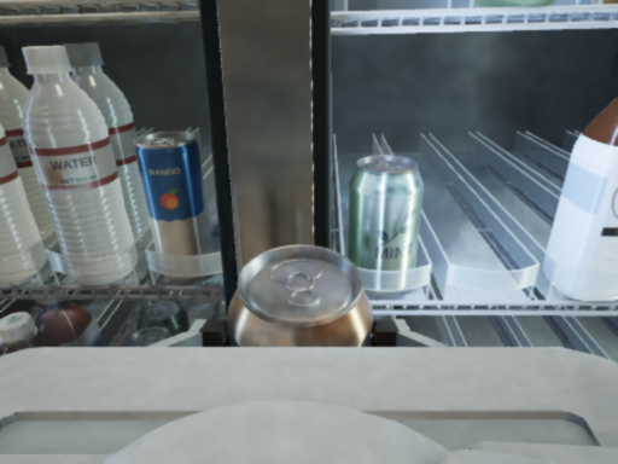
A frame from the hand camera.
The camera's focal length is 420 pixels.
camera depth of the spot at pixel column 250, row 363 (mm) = 129
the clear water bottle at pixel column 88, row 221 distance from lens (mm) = 364
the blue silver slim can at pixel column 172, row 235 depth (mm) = 371
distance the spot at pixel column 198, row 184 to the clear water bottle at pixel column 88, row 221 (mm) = 101
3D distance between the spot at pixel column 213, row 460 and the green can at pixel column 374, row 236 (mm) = 319
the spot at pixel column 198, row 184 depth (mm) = 368
